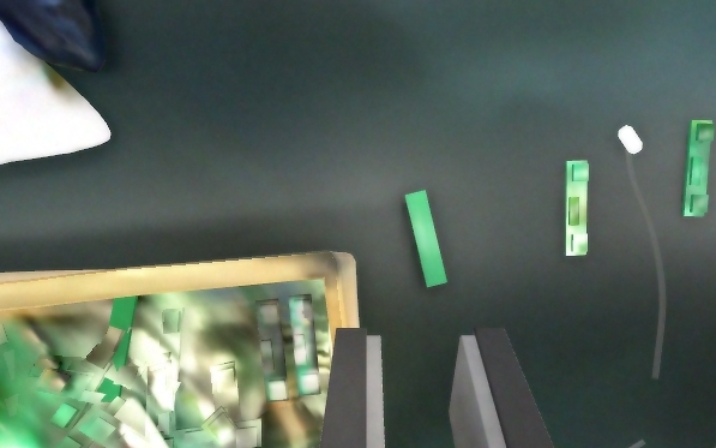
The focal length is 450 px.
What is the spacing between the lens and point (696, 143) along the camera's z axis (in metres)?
0.183

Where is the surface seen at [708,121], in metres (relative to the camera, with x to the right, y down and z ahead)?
(0.145, -0.042, 0.182)

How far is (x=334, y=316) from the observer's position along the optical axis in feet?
0.422

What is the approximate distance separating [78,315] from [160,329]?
33mm

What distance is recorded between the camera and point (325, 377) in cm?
17.6

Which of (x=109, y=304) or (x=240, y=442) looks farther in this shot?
(x=109, y=304)

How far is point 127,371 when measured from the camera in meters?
0.162

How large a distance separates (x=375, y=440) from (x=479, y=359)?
27 millimetres

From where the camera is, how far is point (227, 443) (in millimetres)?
157

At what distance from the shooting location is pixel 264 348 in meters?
0.167

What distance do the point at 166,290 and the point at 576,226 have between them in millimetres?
159

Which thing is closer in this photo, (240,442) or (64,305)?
(240,442)

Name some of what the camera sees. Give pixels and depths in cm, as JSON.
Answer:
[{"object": "green strip", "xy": [578, 168], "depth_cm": 18.3}]

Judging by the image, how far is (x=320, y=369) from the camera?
0.176m

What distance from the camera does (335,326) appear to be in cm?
12.9

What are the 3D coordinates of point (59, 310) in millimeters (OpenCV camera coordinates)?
(-116, 34, 176)
